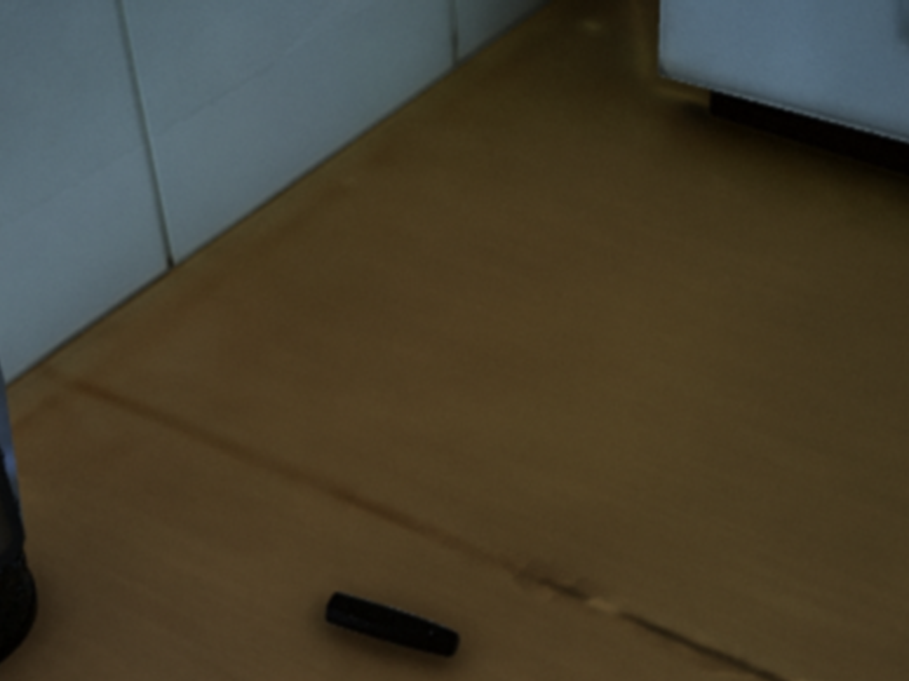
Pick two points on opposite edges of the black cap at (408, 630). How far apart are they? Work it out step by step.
Real size ≈ 5.5 cm
Opposite edges: (326, 606), (458, 645)
Size in pixels = √((458 - 326)² + (645 - 606)²) = 138 px
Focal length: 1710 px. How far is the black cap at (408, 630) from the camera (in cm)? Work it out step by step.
Depth = focal length · real size / size in pixels = 1710 · 5.5 / 138 = 68.2 cm
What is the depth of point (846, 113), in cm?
88.2
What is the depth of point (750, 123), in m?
0.948
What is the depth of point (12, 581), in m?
0.655
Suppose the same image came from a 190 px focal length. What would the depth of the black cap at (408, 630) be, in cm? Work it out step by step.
Depth = focal length · real size / size in pixels = 190 · 5.5 / 138 = 7.6 cm
